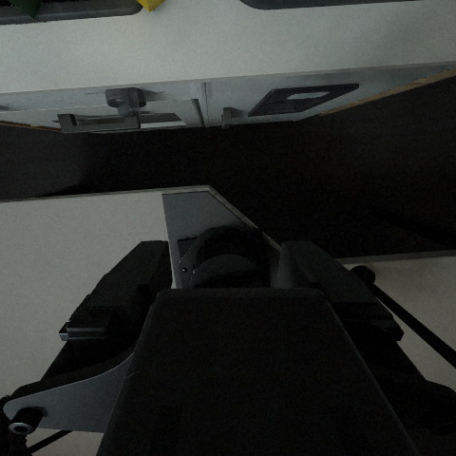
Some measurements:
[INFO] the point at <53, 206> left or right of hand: left
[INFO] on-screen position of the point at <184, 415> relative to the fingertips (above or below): below
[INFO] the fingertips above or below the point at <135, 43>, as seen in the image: below
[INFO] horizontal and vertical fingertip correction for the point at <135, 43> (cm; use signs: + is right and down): -6.8, -11.3
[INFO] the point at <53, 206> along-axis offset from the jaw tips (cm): 22.8
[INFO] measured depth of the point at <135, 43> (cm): 17.2
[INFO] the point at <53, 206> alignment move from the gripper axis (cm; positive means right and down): -25.5, 5.9
